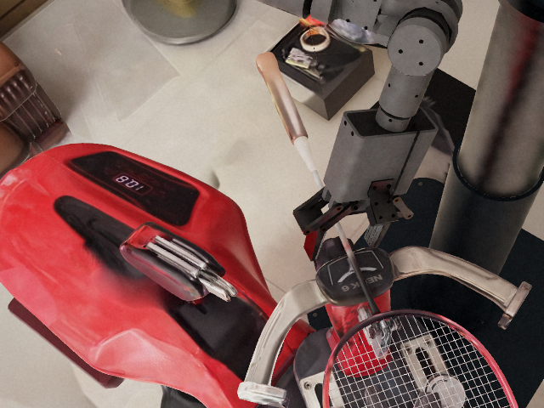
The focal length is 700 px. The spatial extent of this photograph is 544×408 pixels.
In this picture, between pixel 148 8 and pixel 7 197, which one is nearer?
pixel 7 197

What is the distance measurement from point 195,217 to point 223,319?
0.200m

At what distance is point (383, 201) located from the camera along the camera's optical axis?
0.753 metres

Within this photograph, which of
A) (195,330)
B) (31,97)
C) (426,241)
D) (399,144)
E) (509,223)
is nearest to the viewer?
(399,144)

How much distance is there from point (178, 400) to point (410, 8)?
4.234 feet

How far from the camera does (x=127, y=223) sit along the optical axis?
1.042 metres

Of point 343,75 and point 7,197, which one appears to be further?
point 343,75

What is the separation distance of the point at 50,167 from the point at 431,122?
65.0 cm

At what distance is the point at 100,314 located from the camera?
102.5 cm

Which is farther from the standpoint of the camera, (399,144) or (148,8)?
(148,8)

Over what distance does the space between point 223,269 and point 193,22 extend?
1811 millimetres

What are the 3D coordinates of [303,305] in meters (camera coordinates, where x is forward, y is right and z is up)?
(0.811, 0.036, -0.118)

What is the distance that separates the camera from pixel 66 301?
1.045m

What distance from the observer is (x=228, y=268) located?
3.334 feet

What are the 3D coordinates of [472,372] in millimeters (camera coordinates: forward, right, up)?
(1557, 448, -377)

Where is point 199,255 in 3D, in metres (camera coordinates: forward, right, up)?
(0.864, -0.090, -0.064)

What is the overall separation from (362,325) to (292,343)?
0.829 feet

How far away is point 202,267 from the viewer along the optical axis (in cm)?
84.9

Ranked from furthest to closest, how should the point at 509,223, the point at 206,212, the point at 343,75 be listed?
the point at 343,75
the point at 509,223
the point at 206,212

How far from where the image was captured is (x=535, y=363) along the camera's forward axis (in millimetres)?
1557

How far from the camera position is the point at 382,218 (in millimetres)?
743

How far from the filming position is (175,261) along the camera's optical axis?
862mm

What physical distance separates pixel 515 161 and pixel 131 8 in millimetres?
1890
